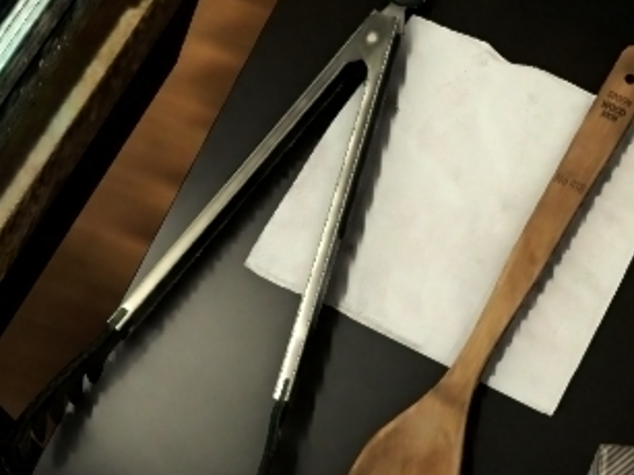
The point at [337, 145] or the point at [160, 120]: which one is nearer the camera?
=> the point at [337, 145]
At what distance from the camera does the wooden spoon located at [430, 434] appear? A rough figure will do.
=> 59 cm
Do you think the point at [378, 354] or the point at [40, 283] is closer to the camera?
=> the point at [378, 354]
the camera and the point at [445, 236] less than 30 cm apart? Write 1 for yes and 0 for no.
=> 0
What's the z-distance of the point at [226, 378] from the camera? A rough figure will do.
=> 62 cm
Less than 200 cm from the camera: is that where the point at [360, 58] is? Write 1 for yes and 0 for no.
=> 1
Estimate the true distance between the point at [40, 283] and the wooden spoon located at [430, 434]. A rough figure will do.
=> 93 cm
